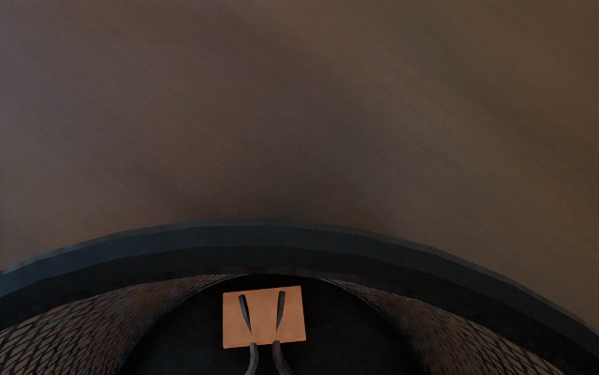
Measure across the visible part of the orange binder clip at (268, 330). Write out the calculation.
Real span: about 1.9 cm
Edge pixels: (222, 330), (304, 330)
Span in the image = 304 - 222 = 82 px
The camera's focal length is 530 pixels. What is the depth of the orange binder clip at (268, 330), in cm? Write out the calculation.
Distance = focal length * real span / span in the image = 530 * 1.9 / 82 = 12.3 cm
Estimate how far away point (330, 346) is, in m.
0.132
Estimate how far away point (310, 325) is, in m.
0.132
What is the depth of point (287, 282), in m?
0.133
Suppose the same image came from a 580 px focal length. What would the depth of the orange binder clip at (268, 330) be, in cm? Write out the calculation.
Distance = focal length * real span / span in the image = 580 * 1.9 / 82 = 13.4 cm
